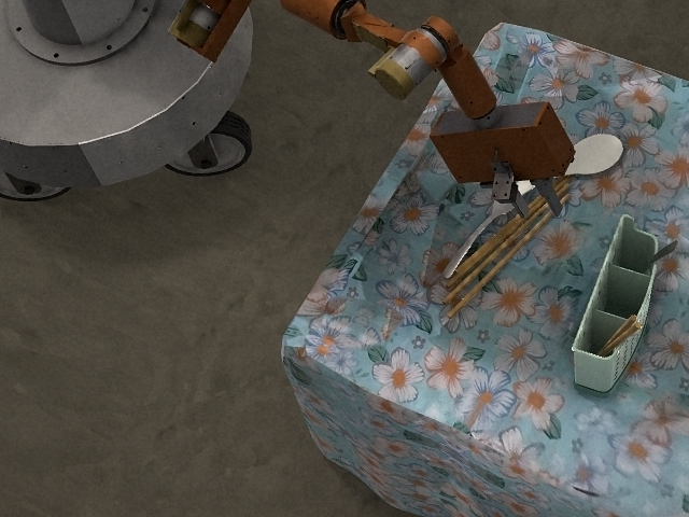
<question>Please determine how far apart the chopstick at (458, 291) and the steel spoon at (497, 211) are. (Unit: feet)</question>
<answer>0.4 feet</answer>
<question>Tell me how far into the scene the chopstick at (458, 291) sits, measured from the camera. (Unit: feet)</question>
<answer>7.2 feet</answer>
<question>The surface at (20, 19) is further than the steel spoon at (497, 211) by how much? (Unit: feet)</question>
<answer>1.4 feet</answer>
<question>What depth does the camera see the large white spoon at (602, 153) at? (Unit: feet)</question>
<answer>7.4 feet</answer>
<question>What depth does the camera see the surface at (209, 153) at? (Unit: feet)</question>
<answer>9.0 feet</answer>
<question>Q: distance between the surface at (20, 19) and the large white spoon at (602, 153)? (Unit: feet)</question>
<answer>3.3 feet</answer>
